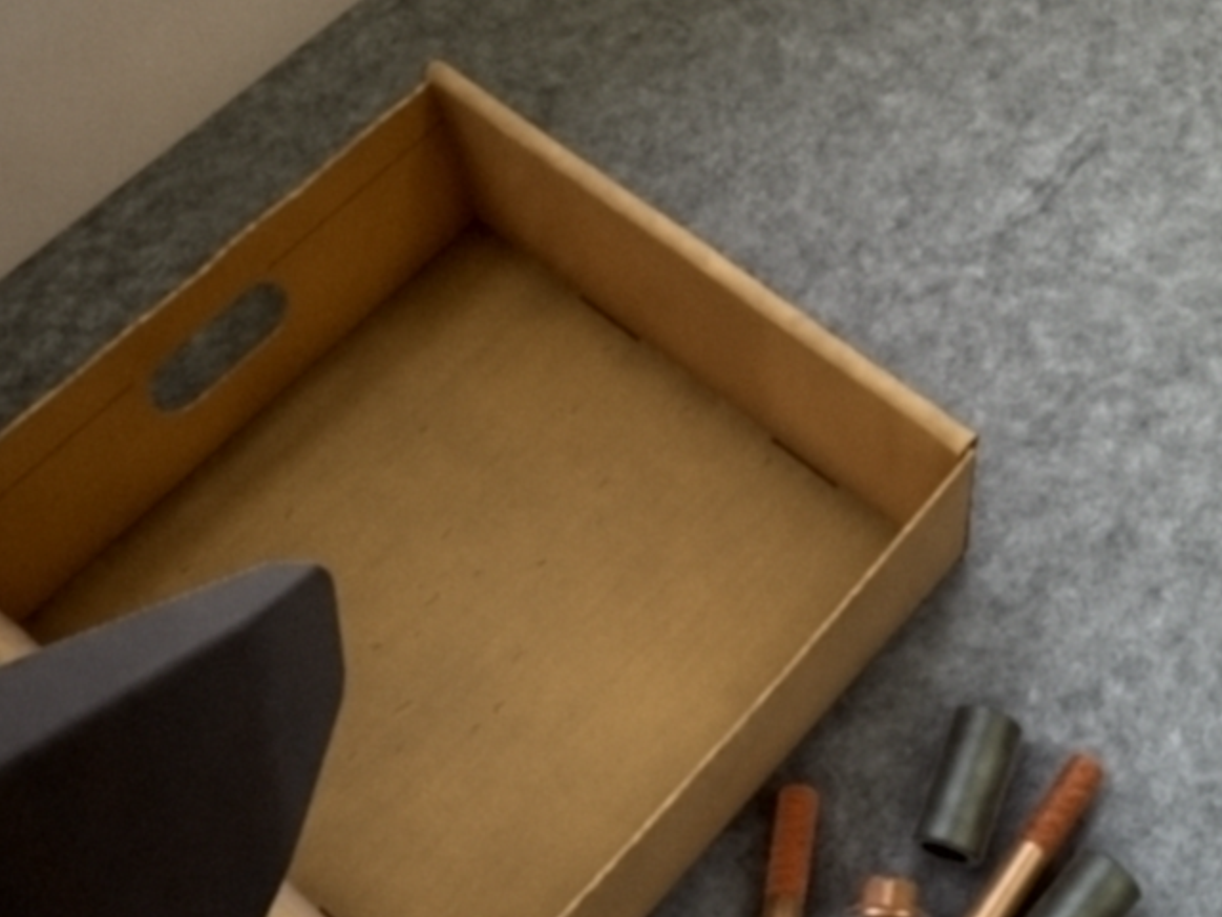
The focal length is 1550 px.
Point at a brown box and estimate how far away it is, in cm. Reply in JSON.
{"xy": [476, 446], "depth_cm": 43.0}
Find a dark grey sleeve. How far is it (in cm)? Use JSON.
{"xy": [1079, 891], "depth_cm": 36.3}
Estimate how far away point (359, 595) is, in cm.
41.1
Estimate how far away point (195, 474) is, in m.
0.427
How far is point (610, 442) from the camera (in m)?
0.430
